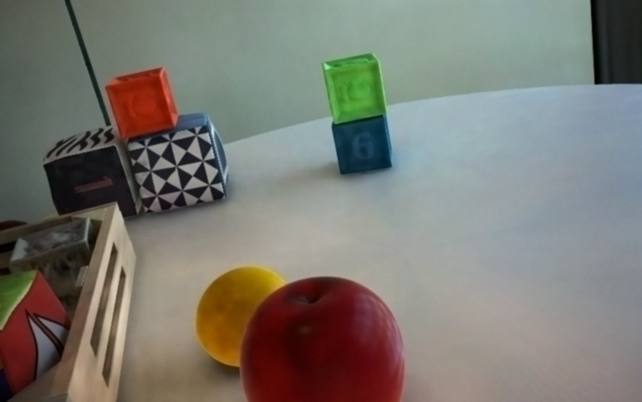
Question: Of the two, the point at (321, 280) and the red orange block at (142, 115), which one is farther back?
Answer: The red orange block at (142, 115) is the more distant one.

Question: At what distance from the camera does the green block at (346, 75) appear?
Answer: I'd say 61.5 cm.

Question: Say which is nearer to the lens: the point at (247, 268) or the point at (280, 140).
Answer: Going with the point at (247, 268).

Question: Could you check if the point at (146, 217) is closer to the camera than 27 cm? True or false?
Answer: False.

Question: The point at (580, 318): more than 24 cm from the lens or not? True or false?
Answer: True.

Question: What's nearer the camera in this picture, the point at (343, 194) or the point at (555, 204)?
Answer: The closer one is the point at (555, 204).

Question: What is the true 3D distance from the green block at (346, 75) to the red orange block at (142, 115)?
Answer: Best guess: 20.4 cm.

